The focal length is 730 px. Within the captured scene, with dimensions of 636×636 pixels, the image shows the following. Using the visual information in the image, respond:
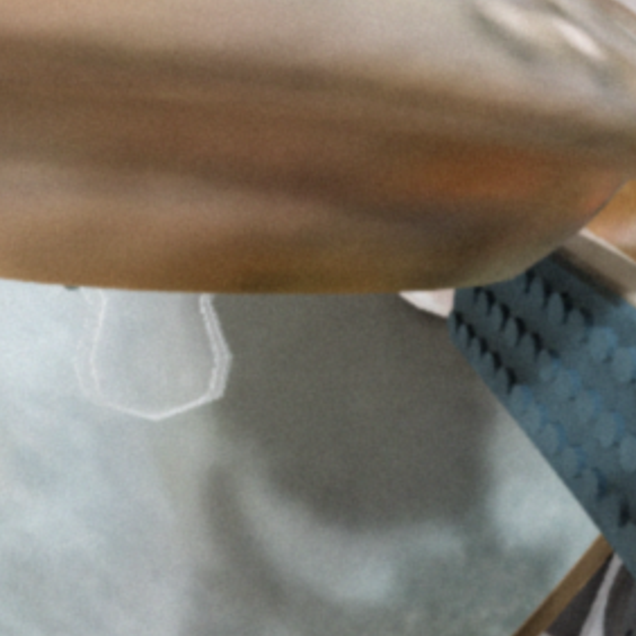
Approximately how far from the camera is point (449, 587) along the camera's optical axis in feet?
0.94

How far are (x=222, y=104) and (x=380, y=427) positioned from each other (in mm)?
265

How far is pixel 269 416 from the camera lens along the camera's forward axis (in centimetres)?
27.7

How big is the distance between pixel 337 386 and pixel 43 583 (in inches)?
5.36

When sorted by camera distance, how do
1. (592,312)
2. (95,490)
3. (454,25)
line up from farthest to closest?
(95,490) > (592,312) > (454,25)

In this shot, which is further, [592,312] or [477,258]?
[592,312]

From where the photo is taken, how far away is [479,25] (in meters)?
0.03

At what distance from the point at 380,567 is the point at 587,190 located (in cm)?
26.1

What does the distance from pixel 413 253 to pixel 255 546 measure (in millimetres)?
253

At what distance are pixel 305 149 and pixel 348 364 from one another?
25.5 centimetres

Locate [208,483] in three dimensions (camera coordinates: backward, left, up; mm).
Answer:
(-271, 40, -63)

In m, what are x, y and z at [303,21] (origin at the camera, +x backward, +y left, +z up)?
(-0.022, 0.000, 0.009)

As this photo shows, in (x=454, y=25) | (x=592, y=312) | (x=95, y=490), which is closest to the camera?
(x=454, y=25)

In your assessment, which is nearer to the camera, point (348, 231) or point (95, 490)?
point (348, 231)

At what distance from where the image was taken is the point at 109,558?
0.26 m

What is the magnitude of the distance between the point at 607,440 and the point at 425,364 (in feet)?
0.76

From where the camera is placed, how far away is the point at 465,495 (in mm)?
291

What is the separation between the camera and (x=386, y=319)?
289mm

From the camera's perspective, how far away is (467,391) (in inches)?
11.57

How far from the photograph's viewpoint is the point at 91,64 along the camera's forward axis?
22 mm

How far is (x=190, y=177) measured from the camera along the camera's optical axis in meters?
0.03

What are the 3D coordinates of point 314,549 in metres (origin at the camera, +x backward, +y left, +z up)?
(-0.277, -0.001, -0.090)

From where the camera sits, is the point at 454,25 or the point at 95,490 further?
the point at 95,490
